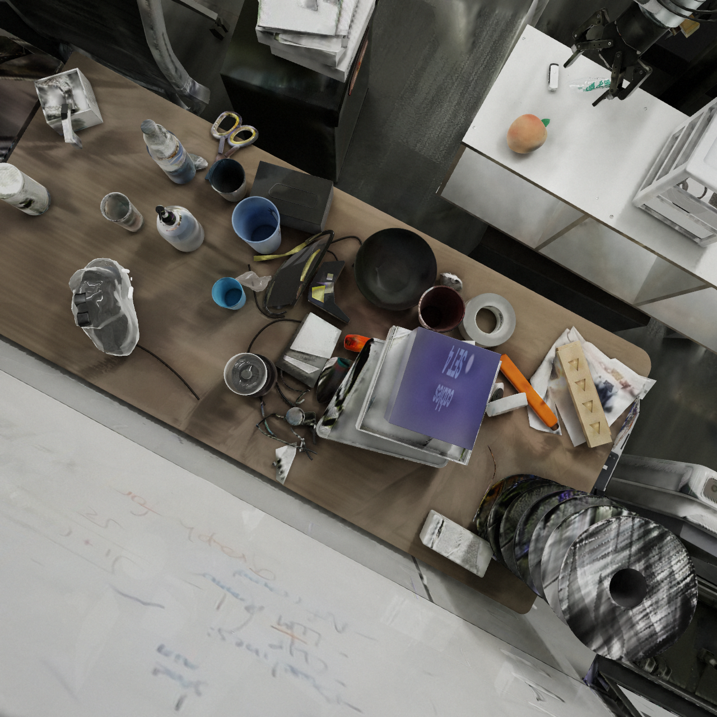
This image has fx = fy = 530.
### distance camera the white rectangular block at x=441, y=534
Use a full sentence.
The camera sees the white rectangular block at x=441, y=534 at a depth of 1.088 m.

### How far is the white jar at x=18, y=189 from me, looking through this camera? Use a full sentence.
From where the picture was taken, the white jar at x=18, y=189 is about 1.037 m away.

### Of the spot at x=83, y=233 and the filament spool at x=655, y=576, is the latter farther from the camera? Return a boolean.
false

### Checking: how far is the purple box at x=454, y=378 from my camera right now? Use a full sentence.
In this image, the depth of the purple box at x=454, y=378 is roughly 0.906 m.

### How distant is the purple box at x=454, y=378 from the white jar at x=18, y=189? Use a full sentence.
The straight-line distance between the white jar at x=18, y=189 and the purple box at x=454, y=378 is 0.917 m.

